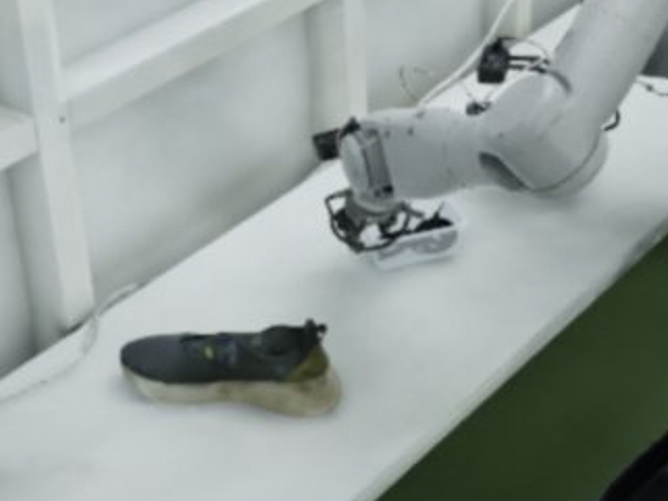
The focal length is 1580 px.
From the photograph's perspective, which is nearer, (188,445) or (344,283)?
(188,445)

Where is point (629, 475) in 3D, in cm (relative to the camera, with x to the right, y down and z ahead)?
(47.0, 35.8, 251.2)

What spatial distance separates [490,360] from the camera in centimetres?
199.3

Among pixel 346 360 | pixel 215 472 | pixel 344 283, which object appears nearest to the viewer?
pixel 215 472

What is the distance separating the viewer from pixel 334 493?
1.789 metres

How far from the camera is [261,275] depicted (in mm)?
2186

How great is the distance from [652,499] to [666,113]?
2.040ft

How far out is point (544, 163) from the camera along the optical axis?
1.643 m

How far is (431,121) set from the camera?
1.801 meters

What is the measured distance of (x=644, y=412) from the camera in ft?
10.108

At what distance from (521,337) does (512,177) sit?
366 mm

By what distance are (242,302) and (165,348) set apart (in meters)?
0.210

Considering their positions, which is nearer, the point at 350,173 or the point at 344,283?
the point at 350,173

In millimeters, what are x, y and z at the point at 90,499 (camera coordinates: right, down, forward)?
(-275, 282, 1799)

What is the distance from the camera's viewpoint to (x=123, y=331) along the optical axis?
82.01 inches

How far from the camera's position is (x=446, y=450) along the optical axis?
3010mm

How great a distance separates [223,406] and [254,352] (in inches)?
3.76
